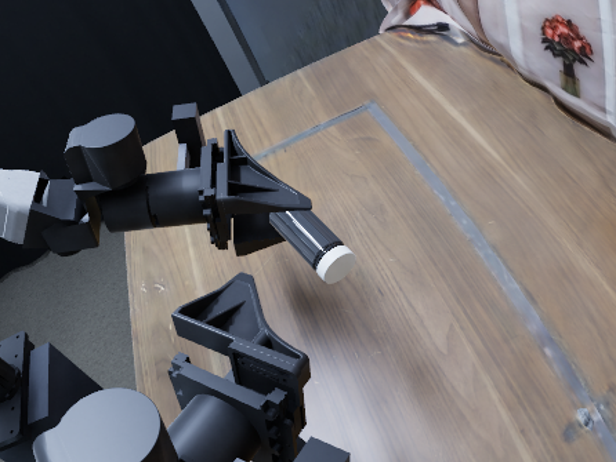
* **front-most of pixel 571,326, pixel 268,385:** pixel 268,385
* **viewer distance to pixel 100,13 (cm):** 196
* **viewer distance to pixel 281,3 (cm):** 221
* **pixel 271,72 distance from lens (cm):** 240
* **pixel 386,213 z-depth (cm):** 76
